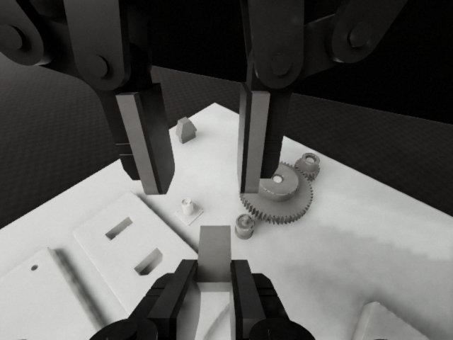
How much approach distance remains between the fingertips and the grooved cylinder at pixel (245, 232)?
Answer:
7.3 cm
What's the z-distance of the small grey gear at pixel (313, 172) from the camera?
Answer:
18.5 cm
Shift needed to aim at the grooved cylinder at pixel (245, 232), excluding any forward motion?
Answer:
right by 1.8 cm / up by 0.4 cm
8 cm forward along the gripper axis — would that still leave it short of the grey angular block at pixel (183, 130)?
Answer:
yes
